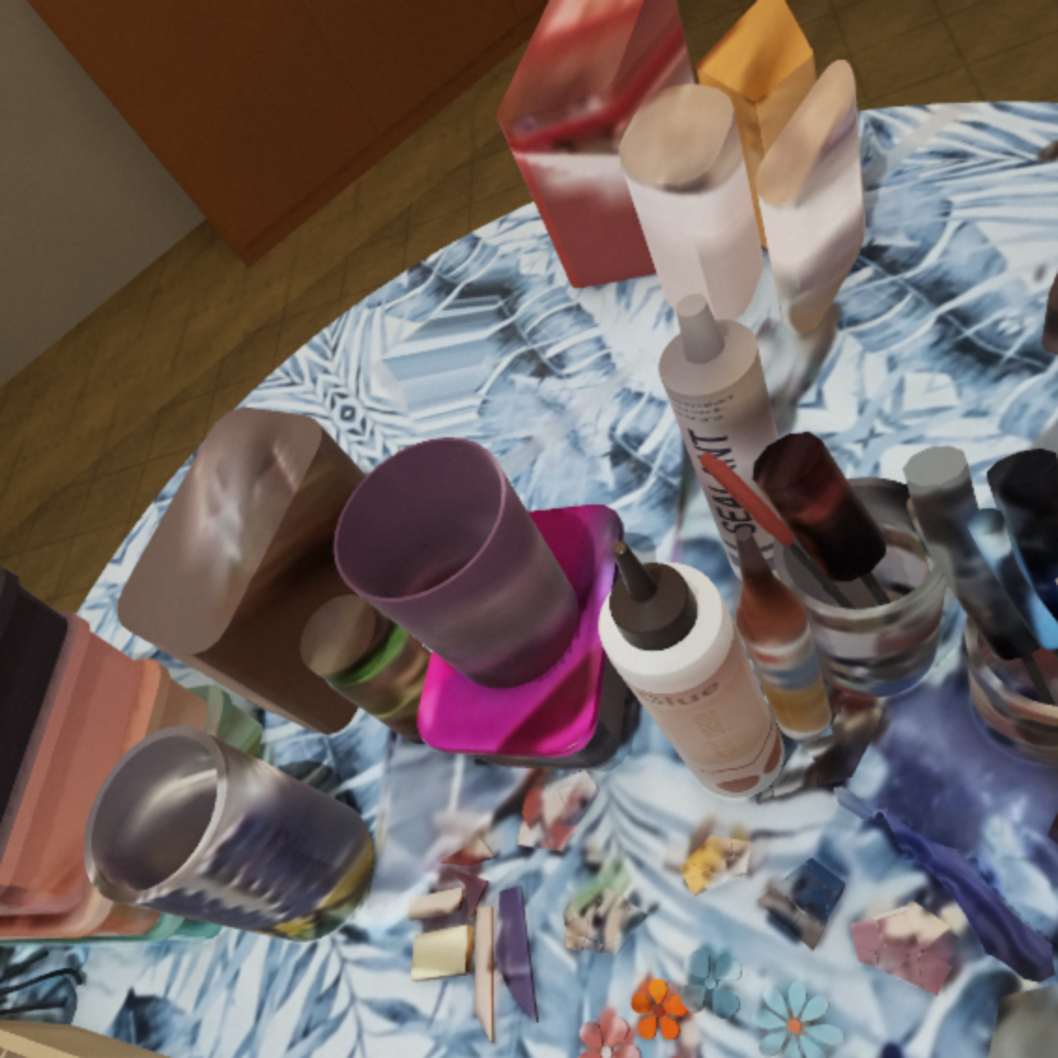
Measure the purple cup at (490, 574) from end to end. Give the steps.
Physical size ≈ 15.2 cm
Endpoints: (364, 477), (573, 638)
Size in the image = √((573 − 364)² + (638 − 477)²) = 264 px
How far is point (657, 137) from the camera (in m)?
0.611
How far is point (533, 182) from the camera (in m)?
0.683
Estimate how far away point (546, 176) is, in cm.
67.6
